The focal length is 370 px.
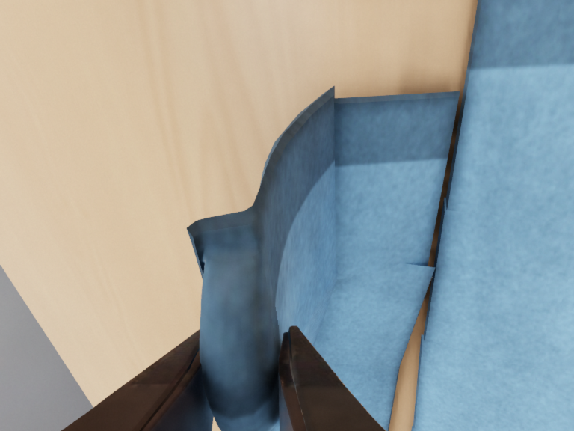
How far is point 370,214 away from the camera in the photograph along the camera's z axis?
0.150 metres

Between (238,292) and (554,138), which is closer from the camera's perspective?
(238,292)

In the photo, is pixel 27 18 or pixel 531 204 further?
pixel 27 18

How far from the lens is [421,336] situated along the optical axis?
0.198m

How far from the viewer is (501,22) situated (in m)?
0.113

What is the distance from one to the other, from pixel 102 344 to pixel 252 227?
457 millimetres

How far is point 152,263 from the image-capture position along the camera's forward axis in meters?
0.292

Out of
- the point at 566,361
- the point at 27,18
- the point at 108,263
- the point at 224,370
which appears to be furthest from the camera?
the point at 108,263

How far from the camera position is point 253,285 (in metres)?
0.062

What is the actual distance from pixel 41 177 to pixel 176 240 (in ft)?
0.447

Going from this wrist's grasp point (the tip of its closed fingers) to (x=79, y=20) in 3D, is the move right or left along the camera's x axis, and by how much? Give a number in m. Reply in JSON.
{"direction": "left", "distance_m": 0.101}

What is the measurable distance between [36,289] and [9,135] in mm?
232

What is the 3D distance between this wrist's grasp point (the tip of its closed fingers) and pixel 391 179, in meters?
0.089

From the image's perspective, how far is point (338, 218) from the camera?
149 millimetres

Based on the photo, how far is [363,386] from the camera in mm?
231

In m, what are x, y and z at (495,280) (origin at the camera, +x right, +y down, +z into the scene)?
(0.089, 0.028, 0.159)

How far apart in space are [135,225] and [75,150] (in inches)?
2.57

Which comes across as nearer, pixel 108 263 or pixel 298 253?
pixel 298 253

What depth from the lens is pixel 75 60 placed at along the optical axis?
213mm

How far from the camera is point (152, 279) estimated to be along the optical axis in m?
0.306

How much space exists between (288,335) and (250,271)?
2.1cm

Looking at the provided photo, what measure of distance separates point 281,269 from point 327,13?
0.101 metres

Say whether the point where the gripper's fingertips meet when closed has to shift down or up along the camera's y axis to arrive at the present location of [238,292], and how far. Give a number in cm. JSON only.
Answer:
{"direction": "up", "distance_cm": 1.7}

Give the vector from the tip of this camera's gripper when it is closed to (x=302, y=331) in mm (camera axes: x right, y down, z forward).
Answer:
(13, 13, 58)

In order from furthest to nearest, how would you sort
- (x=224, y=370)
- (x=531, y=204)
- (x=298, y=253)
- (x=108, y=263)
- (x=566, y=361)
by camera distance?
(x=108, y=263), (x=566, y=361), (x=531, y=204), (x=298, y=253), (x=224, y=370)

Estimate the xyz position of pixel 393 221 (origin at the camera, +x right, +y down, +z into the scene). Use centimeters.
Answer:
(4.4, 0.2, 15.4)

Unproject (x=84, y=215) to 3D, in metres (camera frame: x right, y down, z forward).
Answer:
(-0.163, 0.000, 0.301)
